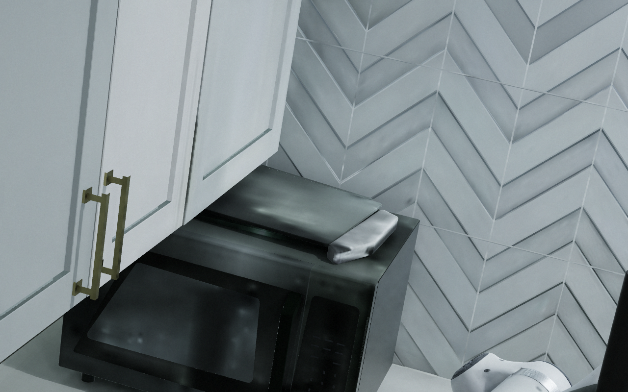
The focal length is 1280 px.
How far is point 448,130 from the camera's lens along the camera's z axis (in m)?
2.333

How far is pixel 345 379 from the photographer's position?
2.057 m

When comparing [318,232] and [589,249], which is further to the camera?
[589,249]

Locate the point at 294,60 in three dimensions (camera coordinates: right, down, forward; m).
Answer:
(-0.036, -0.254, 2.380)

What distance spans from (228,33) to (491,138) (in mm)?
567

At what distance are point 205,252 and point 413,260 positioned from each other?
51.3cm

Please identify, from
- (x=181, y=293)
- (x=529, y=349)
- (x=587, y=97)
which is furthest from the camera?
(x=529, y=349)

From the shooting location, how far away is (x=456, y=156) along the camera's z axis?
2.342 metres

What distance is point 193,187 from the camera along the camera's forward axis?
1999 millimetres

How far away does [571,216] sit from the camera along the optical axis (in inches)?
90.99

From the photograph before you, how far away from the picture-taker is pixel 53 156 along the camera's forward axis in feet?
4.963

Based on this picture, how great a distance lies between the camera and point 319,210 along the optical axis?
2.207 meters

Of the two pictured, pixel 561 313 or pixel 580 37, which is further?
pixel 561 313

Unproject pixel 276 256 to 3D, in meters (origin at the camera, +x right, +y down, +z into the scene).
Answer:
(-0.059, 0.096, 2.046)

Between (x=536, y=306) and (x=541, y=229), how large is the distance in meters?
0.151

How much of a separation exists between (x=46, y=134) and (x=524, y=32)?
3.429 feet

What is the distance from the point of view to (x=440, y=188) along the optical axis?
2.368 metres
